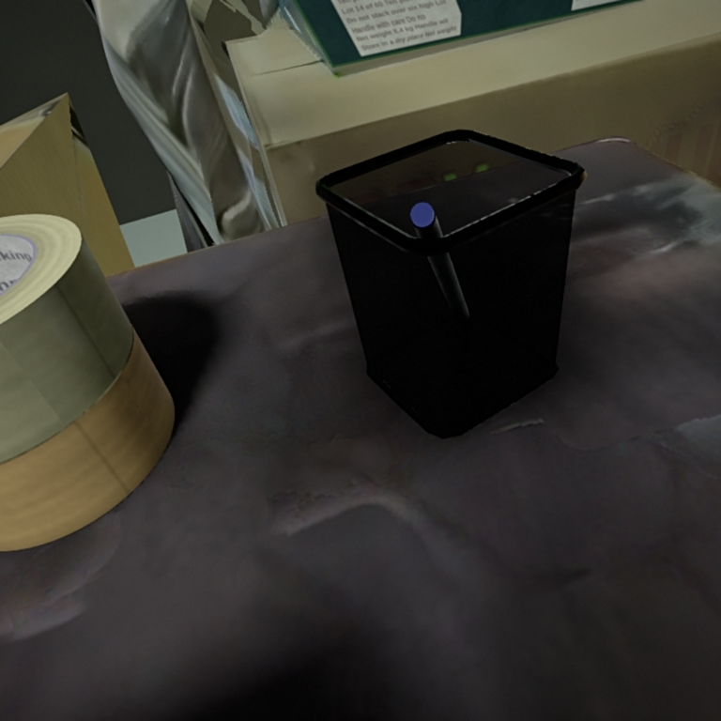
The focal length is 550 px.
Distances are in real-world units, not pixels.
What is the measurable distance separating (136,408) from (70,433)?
0.032 meters

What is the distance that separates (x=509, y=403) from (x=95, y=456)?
176 mm

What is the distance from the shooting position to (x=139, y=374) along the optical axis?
0.807ft

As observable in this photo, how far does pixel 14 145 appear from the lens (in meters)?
0.778

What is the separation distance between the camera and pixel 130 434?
239 millimetres

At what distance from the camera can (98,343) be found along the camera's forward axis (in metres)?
0.219

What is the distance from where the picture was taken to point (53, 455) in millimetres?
212

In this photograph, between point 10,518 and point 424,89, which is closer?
point 10,518

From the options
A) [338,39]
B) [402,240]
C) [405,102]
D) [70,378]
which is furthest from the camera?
[338,39]

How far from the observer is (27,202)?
74.5 cm

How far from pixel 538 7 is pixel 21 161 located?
26.66 inches

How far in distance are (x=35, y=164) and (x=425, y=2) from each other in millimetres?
613

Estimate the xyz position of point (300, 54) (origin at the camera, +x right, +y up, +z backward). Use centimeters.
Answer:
(-6.2, 31.7, -57.2)

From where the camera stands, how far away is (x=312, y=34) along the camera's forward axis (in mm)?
471

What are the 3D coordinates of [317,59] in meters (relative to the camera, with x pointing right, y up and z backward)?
(-0.043, 0.301, -0.551)

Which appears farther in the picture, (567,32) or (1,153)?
(1,153)

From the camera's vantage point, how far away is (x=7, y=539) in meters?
0.227
